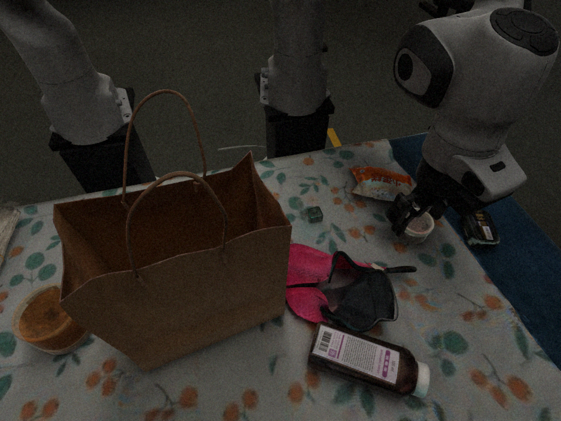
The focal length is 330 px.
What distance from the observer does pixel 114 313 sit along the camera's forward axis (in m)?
0.328

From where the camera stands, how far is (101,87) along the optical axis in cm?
71.5

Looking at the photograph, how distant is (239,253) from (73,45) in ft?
1.919

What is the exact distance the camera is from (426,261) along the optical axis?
1.876 feet

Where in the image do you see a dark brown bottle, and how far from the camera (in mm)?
(399, 364), 434 mm

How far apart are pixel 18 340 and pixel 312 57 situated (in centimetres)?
73.6

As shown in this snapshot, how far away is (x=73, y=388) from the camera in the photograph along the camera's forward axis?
45.2 cm

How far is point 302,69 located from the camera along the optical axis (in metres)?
0.738

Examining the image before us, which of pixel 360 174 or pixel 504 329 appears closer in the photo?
pixel 504 329

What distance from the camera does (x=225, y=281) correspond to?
36.1 cm

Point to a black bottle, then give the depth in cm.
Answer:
(484, 234), 57.7 cm

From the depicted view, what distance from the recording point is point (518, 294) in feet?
1.772

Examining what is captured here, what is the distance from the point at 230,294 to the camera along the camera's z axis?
0.395m

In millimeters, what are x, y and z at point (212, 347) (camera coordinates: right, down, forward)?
(-100, 202, 486)

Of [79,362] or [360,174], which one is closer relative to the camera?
[79,362]

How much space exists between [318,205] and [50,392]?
0.507 meters

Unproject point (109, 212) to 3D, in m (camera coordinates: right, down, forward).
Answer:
(-0.191, 0.002, 0.369)

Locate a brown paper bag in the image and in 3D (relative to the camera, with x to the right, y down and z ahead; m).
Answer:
(134, 280), at (-0.130, 0.063, 0.295)

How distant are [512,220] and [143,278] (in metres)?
0.662

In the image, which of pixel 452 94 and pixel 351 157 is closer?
pixel 452 94
